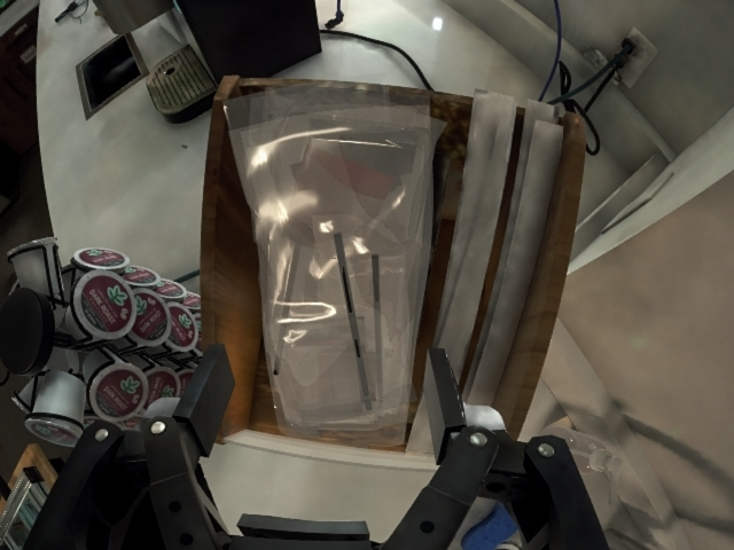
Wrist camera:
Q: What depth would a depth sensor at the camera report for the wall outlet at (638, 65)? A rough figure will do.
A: 18in
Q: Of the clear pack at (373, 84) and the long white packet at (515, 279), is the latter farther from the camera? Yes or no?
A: yes
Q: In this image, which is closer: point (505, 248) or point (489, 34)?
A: point (505, 248)
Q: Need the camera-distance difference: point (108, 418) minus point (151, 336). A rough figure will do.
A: -2in
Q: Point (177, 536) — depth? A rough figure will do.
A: 2in
